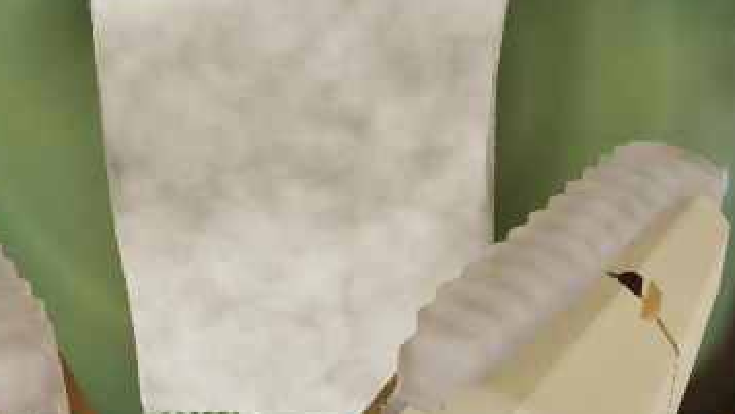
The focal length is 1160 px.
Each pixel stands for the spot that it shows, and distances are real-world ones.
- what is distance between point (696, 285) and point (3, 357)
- 0.088 m
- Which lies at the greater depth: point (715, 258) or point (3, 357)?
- point (715, 258)
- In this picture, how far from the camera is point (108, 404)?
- 0.252 m
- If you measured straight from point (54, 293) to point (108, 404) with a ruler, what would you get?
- 0.027 m
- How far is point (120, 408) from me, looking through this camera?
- 0.253 m
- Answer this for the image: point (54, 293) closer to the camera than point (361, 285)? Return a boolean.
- false
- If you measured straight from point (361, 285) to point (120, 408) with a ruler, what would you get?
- 0.075 m
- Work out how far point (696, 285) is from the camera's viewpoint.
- 0.155 m
